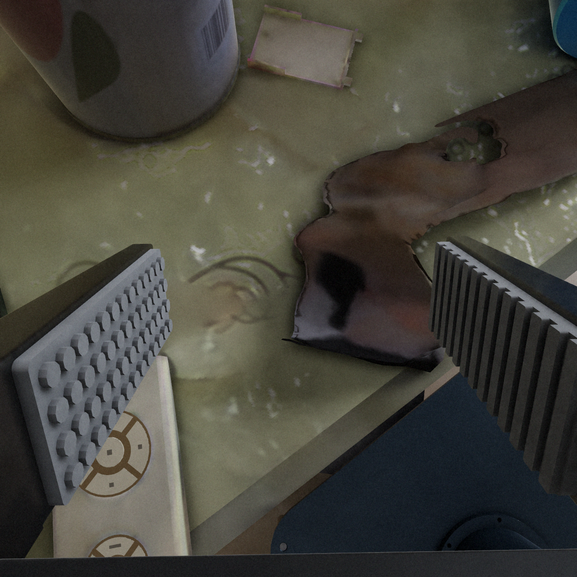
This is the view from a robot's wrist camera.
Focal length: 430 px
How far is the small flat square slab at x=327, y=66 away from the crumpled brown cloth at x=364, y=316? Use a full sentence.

A string stretched from the small flat square slab at x=327, y=66 to the crumpled brown cloth at x=364, y=316 would measure 0.137 meters.

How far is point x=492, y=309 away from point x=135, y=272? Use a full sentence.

A string stretched from point x=492, y=309 to point x=135, y=272 would measure 0.065 meters.

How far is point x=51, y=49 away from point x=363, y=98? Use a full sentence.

A string stretched from point x=51, y=49 to point x=363, y=98 would measure 0.146 meters.

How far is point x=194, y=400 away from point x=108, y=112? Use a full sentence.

A string stretched from point x=194, y=400 to point x=108, y=112 would measure 0.138 meters.

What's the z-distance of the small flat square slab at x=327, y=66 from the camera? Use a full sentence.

The small flat square slab at x=327, y=66 appears at a camera distance of 0.230 meters.

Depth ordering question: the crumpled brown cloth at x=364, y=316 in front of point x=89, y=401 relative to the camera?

No

